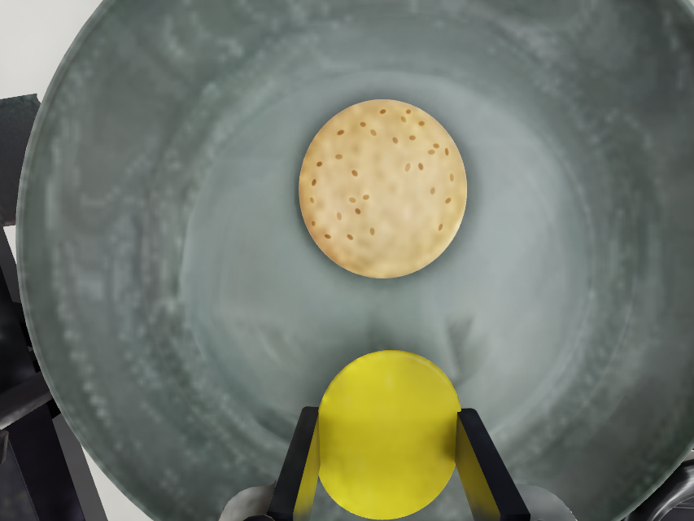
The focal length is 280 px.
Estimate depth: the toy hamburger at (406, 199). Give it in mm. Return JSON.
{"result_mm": 94}
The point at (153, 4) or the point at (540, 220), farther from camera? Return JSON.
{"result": "point at (540, 220)"}
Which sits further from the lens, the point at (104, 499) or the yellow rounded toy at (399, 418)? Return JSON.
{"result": "point at (104, 499)"}
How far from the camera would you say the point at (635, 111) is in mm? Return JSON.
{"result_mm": 90}
